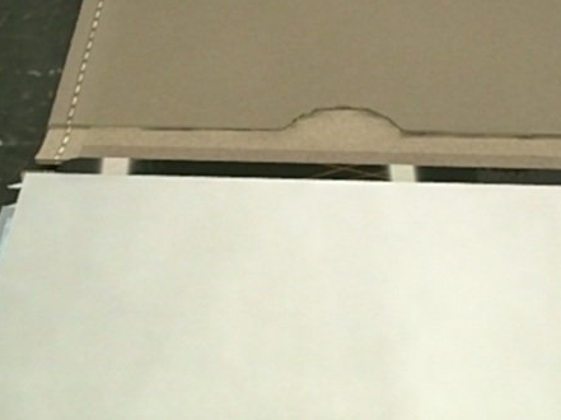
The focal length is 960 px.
distance from camera to the spot at pixel (284, 270): 13.1 centimetres
the spot at pixel (274, 127) range from camera: 16.8 centimetres
the spot at pixel (125, 169) vs the spot at pixel (425, 52) closest: The spot at pixel (125, 169)
the spot at pixel (492, 419) observed depth: 11.8 centimetres
the spot at pixel (414, 259) depth: 13.1 centimetres
spatial distance the spot at pixel (508, 126) to the spot at pixel (274, 127): 4.1 centimetres
measured depth of the spot at pixel (508, 126): 16.6 centimetres
